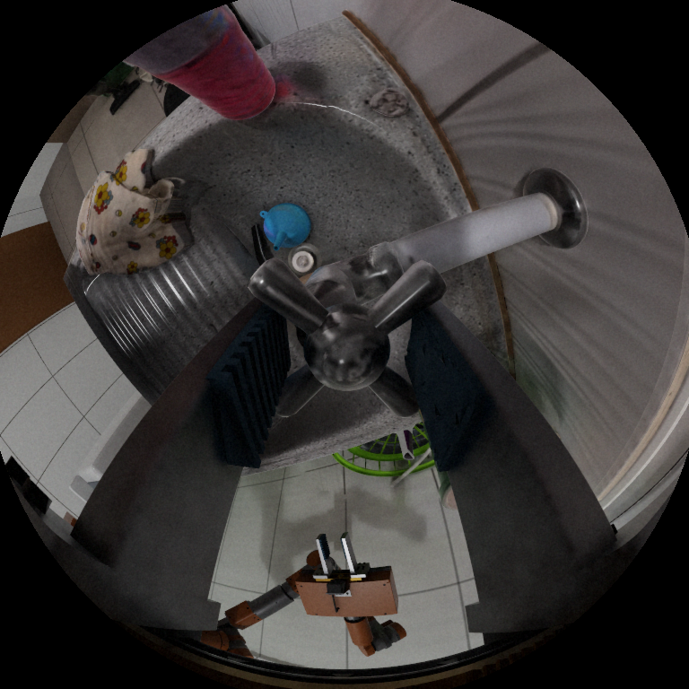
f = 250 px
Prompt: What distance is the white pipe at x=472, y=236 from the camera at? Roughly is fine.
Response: 10 centimetres

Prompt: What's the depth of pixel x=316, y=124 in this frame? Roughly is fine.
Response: 18 centimetres

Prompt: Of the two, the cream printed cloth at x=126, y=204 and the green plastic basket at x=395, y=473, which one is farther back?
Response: The green plastic basket

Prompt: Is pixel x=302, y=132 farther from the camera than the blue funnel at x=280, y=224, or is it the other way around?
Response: The blue funnel at x=280, y=224

